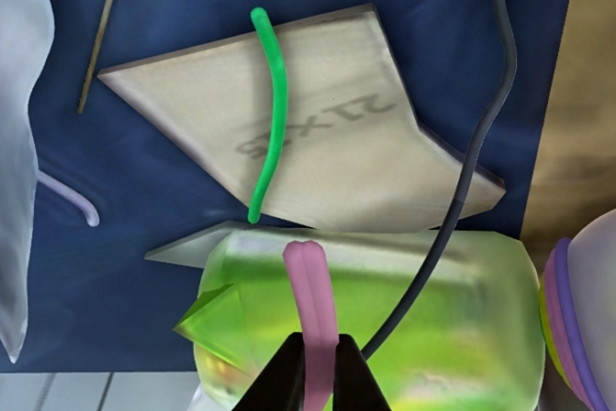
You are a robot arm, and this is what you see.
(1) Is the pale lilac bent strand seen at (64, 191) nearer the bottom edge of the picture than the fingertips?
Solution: No.
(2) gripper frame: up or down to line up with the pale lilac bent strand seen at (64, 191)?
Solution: For pointing at the pale lilac bent strand seen at (64, 191), the required vertical shift in gripper coordinates is down.
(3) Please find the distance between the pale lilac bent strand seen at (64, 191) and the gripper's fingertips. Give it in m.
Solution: 0.212 m away.
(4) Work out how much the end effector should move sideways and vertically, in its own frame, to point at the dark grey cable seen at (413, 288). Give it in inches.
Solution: Move 1.0 in to the right and 1.1 in down.
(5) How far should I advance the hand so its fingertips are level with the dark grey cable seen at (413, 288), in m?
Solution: 0.062 m from the fingertips.
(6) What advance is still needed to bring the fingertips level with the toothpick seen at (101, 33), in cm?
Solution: 12.6 cm or so.
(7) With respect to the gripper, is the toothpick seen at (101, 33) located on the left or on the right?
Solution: From what I can see, left.
